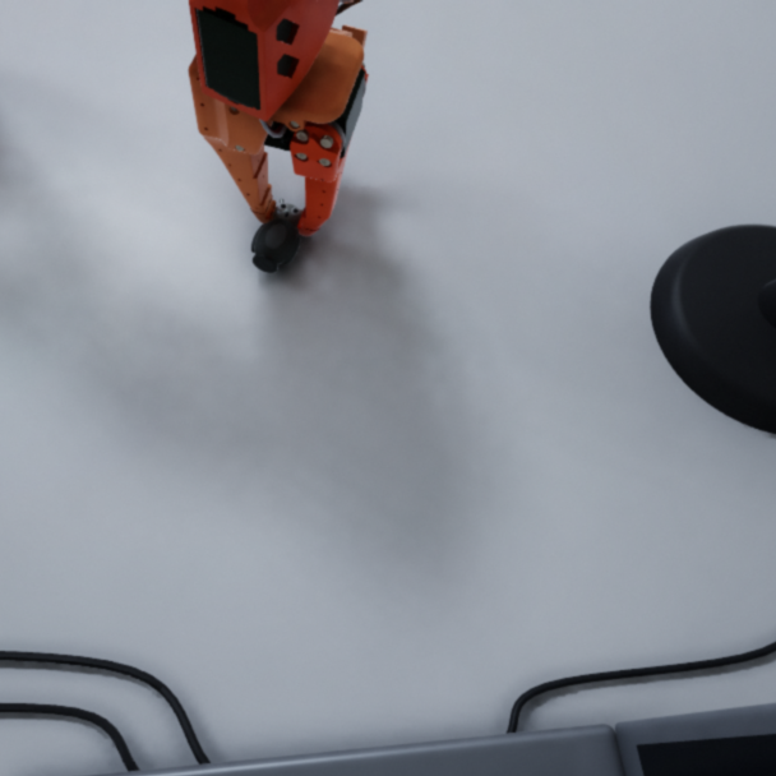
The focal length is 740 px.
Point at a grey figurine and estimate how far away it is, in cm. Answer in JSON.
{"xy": [269, 252], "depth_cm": 36.0}
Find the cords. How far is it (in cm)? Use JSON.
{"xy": [102, 723], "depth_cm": 27.4}
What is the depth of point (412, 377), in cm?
34.7
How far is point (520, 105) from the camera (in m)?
0.427
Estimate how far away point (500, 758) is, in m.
0.265
